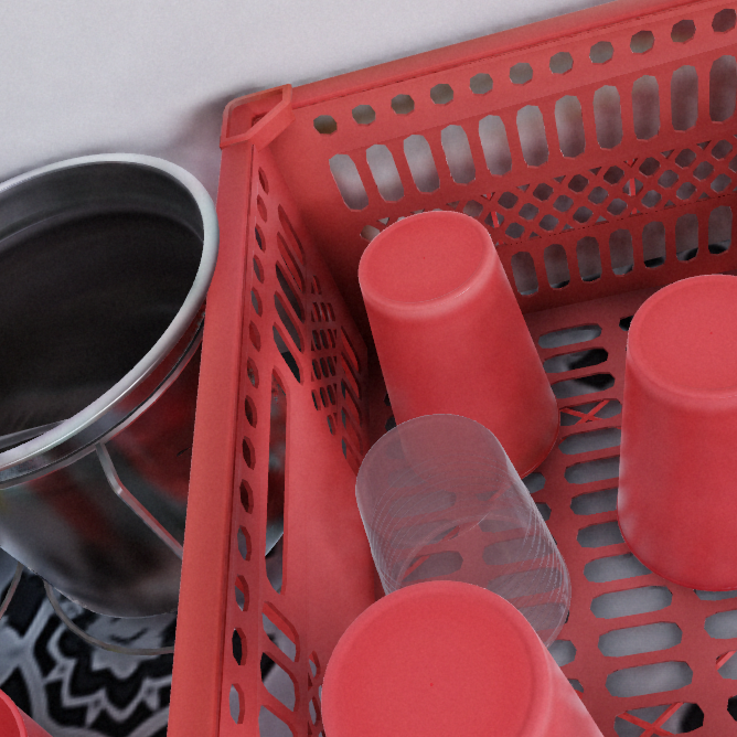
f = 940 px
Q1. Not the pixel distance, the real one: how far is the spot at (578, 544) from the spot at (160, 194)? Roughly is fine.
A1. Around 22 centimetres, point to point.

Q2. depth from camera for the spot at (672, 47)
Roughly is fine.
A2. The spot at (672, 47) sits about 36 centimetres away.

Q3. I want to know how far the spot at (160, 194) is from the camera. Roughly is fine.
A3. 39 centimetres.

